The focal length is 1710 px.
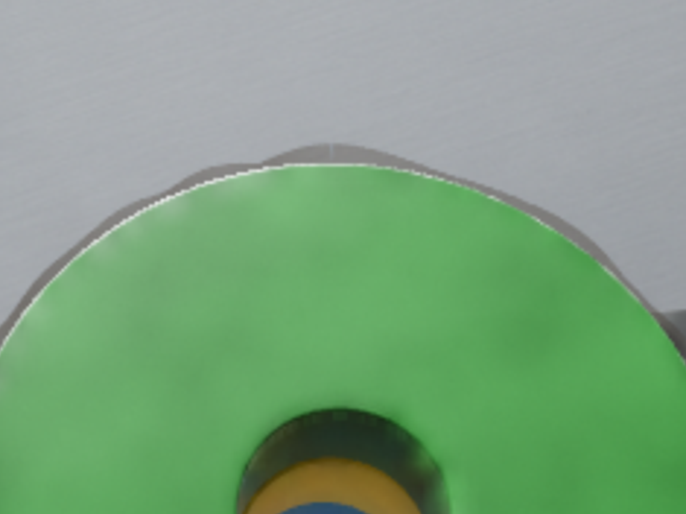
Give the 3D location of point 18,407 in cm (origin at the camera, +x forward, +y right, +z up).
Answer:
(9.3, -1.8, -0.8)

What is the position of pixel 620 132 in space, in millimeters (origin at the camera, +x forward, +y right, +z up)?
(237, 37, 17)

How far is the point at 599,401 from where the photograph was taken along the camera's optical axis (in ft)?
0.315

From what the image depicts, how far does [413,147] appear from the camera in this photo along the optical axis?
23.4 cm

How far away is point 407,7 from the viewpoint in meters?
0.248

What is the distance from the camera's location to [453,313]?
9.8 cm

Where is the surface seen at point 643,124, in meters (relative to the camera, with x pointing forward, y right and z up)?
(0.238, 0.041, 0.018)

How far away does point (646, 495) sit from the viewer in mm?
94

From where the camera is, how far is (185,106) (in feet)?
0.771

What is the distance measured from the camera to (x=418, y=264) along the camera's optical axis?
9.9 cm

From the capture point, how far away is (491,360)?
9.7cm

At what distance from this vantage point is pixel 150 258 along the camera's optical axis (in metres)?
0.098
